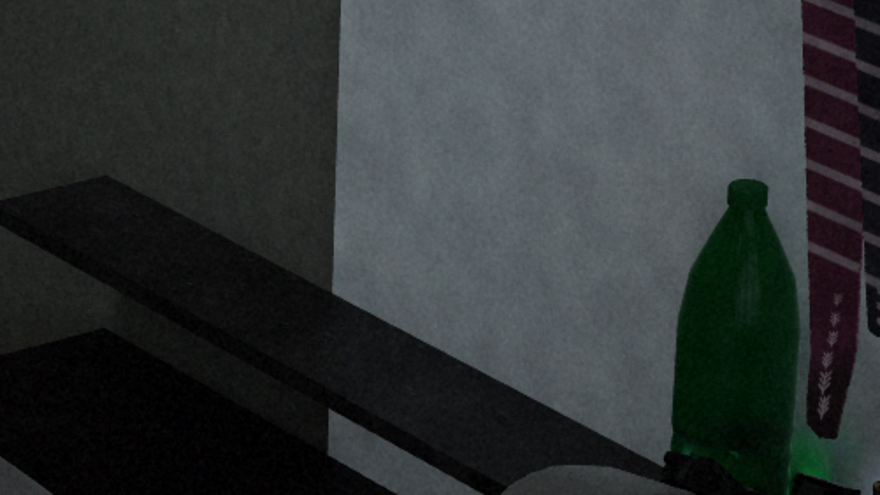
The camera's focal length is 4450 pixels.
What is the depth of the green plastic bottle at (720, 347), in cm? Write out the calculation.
Actual size: about 9.3 cm
Endpoints: (676, 345), (798, 353)
Size in the image = sqrt((798 - 676)^2 + (353 - 345)^2) = 122 px
Distance = focal length * actual size / size in the image = 4450 * 9.3 / 122 = 339.2 cm
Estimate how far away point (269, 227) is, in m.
4.00
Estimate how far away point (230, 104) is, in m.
4.01
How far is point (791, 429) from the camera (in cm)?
339.6
